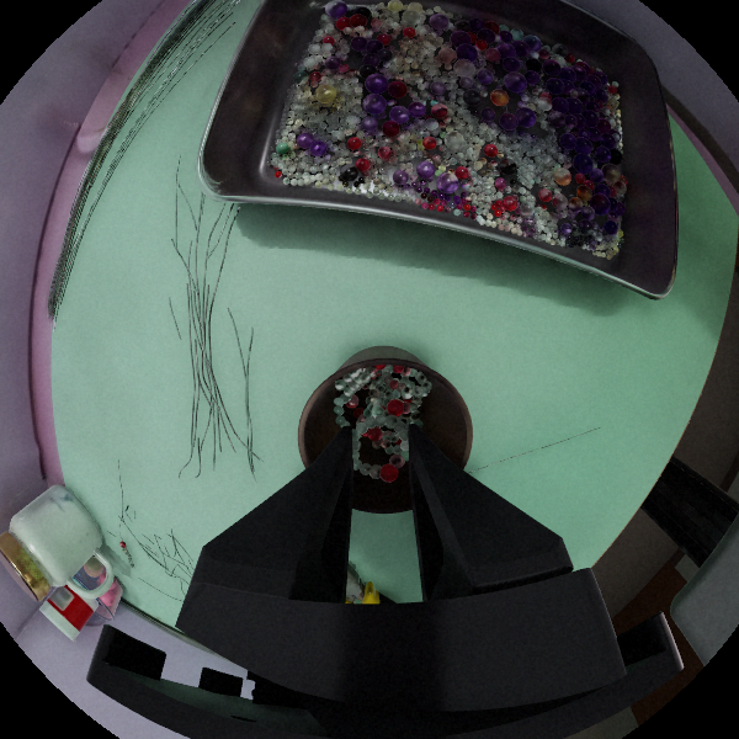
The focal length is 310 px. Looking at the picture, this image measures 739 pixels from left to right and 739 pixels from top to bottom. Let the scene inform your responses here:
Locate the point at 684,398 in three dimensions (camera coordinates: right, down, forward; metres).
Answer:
(0.279, 0.028, 0.174)

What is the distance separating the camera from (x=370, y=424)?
0.12m

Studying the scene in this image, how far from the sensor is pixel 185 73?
0.12 meters

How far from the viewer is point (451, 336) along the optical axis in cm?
16.7

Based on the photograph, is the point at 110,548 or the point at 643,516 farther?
the point at 643,516

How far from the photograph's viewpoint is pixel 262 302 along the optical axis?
0.16m

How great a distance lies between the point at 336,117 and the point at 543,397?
0.21m

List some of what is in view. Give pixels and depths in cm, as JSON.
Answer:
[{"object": "beaded ring", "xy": [387, 469], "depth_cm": 11.2}, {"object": "metal tray", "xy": [250, 120], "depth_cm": 12.3}]

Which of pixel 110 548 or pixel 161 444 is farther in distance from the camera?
pixel 110 548

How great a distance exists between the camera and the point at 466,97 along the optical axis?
0.12 metres

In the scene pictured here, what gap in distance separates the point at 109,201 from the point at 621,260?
35.7 centimetres

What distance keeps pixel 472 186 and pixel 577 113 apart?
0.10m

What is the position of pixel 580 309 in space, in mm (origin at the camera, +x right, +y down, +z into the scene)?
(132, -37, 161)

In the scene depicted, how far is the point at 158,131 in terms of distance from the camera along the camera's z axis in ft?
0.44

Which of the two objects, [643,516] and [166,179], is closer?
[166,179]

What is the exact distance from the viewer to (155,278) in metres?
0.16

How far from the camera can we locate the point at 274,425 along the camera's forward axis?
0.599 ft

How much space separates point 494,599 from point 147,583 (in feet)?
1.37
